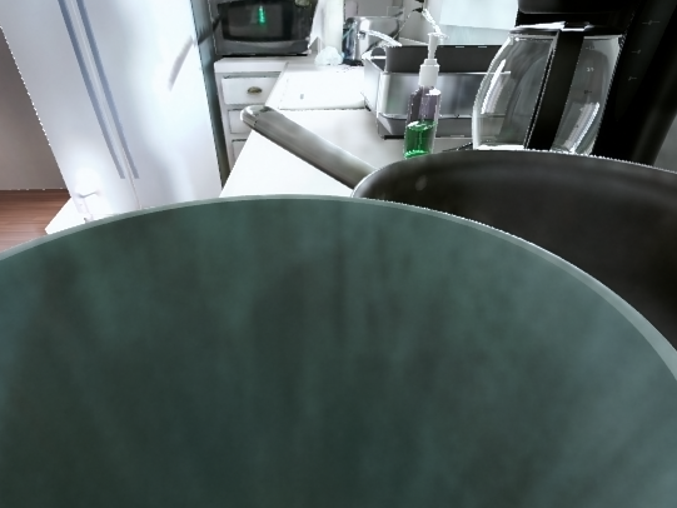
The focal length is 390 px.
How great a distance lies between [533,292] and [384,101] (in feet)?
2.433

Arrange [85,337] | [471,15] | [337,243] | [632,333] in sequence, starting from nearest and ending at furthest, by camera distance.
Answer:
[632,333], [85,337], [337,243], [471,15]

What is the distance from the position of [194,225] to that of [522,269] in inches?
2.53

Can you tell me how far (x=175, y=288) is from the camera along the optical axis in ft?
0.272

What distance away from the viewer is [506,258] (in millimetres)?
67

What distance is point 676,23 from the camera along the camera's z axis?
39.7 cm

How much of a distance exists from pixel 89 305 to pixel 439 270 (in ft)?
0.223

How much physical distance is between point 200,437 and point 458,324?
7.1cm

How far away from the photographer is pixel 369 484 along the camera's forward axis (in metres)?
0.103

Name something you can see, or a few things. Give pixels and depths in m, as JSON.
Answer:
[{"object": "soap bottle", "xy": [421, 98], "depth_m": 0.632}]

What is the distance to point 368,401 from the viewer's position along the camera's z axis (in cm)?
9.7

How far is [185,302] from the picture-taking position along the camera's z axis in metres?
0.085

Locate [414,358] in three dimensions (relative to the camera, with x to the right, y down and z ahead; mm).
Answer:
(17, 24, 86)

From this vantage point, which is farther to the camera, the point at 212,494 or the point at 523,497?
the point at 212,494

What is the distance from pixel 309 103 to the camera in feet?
3.448

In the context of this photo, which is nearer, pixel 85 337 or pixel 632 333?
pixel 632 333

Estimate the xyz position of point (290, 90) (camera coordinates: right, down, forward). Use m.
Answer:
(-0.150, -0.478, 1.209)

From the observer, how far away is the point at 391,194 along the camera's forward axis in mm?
236
